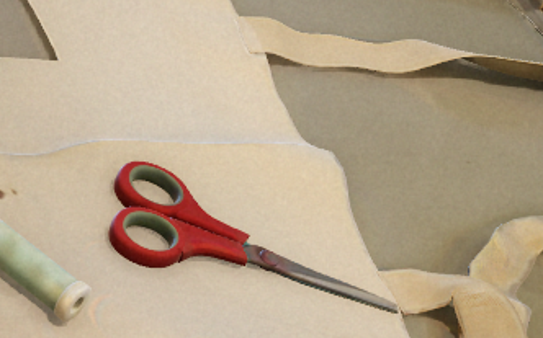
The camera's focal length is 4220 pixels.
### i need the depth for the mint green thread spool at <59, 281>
1.73 meters.

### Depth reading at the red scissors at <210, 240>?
1.81 meters.

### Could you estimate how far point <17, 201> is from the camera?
1.79 meters.

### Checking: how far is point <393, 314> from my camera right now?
1.83 meters.

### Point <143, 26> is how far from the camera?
1.94 meters.

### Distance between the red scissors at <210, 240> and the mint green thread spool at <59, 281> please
0.10 meters.

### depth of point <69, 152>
1.83 meters.

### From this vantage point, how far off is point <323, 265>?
1.84 meters.

